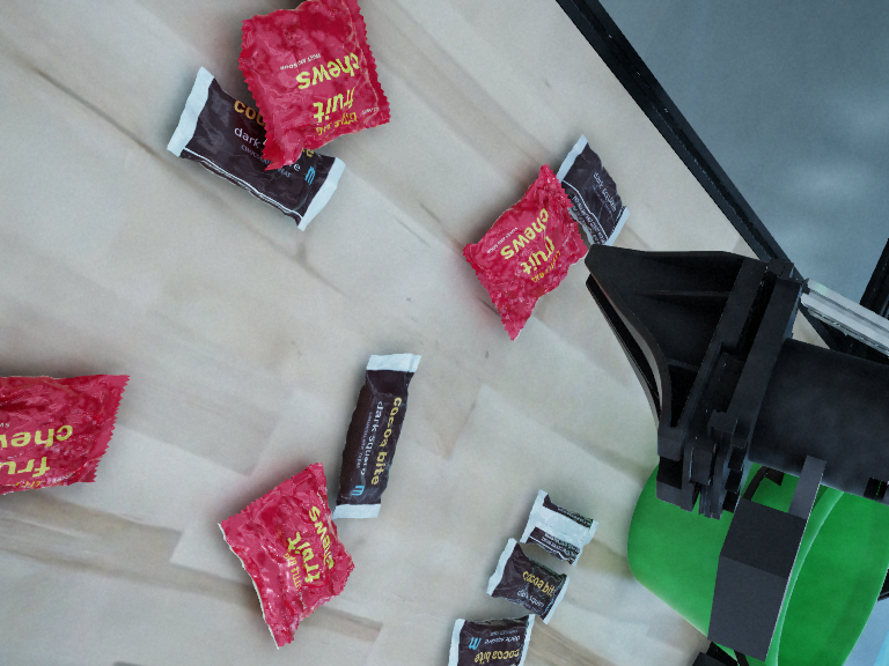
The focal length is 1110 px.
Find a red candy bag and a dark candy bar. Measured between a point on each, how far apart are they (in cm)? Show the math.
Red candy bag: at (306, 47), depth ≈ 41.7 cm
Dark candy bar: at (303, 191), depth ≈ 44.7 cm
Gap in the image plane ≈ 5.0 cm
Depth gap = 44.7 - 41.7 = 3.0 cm
Total distance = √(gap in the image plane² + depth gap²) = √(5.0² + 3.0²) = 5.8 cm
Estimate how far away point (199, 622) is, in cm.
48.5
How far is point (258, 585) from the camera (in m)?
0.49
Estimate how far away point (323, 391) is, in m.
0.50
